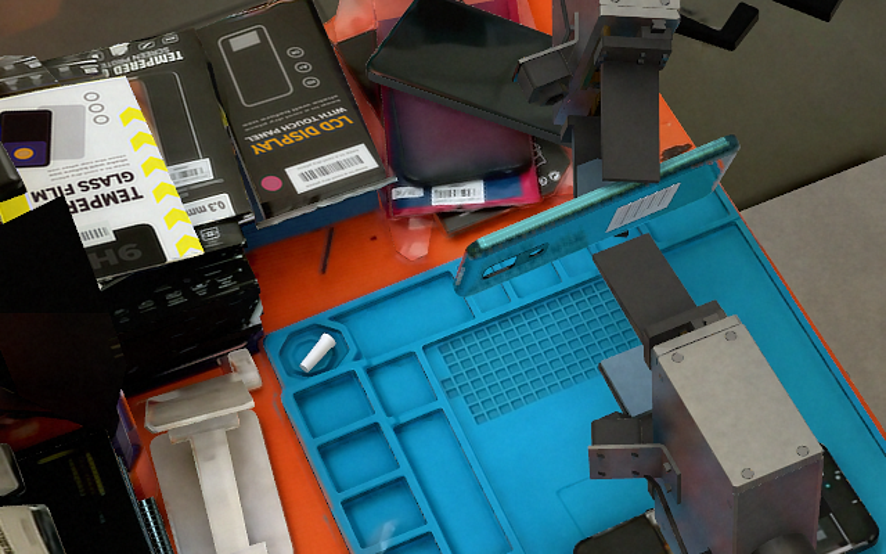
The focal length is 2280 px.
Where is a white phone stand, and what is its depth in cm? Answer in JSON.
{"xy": [193, 464], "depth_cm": 134.2}
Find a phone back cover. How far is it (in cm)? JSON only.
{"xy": [601, 215], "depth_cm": 122.0}
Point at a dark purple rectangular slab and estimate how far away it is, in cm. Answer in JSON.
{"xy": [435, 173], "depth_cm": 145.1}
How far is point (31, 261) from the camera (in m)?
1.197
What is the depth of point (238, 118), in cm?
143.0
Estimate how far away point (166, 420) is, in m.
1.290
